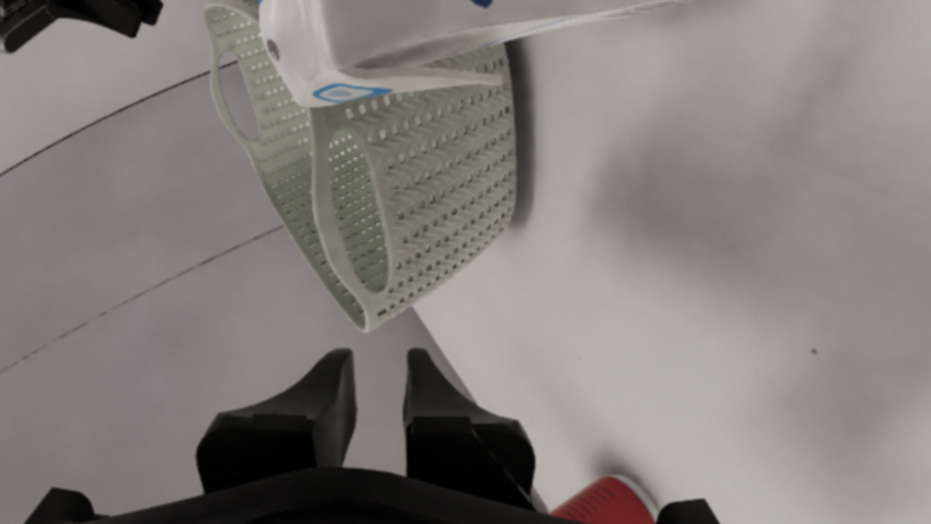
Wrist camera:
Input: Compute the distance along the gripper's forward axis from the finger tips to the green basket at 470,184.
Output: Something like 6.1 cm.
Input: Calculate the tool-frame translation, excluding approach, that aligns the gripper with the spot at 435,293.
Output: Shift 2.9 cm right and 6.1 cm down.
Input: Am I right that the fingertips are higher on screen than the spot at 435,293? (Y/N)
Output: N.
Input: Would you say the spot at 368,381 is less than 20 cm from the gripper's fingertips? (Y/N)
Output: N
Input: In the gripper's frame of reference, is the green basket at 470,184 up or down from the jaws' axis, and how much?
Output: You'd move 5.4 cm up.
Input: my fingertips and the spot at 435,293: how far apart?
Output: About 26.2 cm.
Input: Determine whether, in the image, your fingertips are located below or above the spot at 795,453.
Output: The fingertips appear above the spot at 795,453 in the image.
